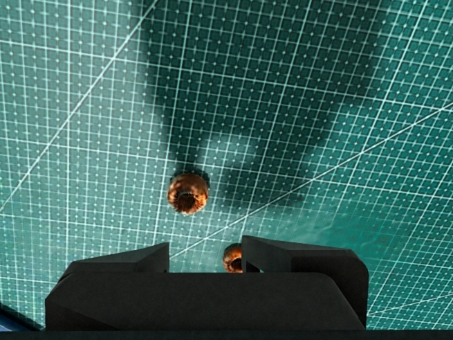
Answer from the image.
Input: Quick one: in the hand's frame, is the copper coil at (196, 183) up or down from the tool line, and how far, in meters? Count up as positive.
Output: 0.027
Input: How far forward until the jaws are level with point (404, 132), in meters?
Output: 0.021
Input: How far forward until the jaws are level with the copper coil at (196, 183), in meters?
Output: 0.019
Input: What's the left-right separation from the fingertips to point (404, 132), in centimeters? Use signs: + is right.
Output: 10.1
